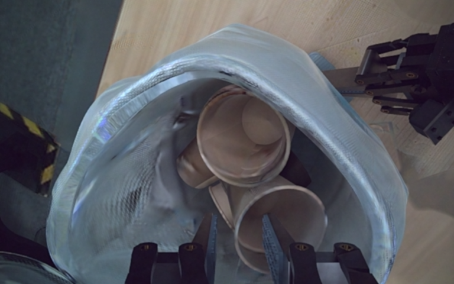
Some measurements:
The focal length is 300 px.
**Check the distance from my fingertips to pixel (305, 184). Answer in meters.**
0.141

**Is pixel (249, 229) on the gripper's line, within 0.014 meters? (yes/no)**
no

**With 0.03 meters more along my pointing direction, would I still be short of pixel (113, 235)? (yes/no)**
yes

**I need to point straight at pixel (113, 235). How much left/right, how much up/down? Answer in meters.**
0.104 to the left / 0.022 down

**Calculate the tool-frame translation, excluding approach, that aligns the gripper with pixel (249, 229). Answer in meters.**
0.011 to the right / 0.024 down

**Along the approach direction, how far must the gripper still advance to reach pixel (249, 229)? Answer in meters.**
0.068

